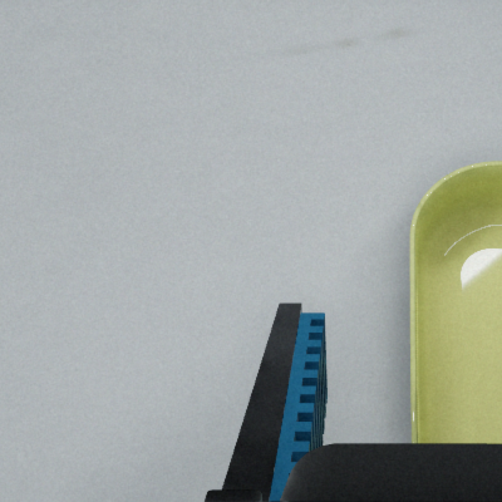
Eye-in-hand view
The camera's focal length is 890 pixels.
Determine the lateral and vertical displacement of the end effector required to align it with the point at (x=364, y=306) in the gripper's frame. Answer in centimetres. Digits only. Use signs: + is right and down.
(-1.1, 2.1)
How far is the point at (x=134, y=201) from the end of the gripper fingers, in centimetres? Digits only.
10.4
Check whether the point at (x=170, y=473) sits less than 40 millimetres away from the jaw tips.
No.
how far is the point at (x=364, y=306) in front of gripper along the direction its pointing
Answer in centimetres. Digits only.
5.2
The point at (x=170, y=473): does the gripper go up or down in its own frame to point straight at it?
down
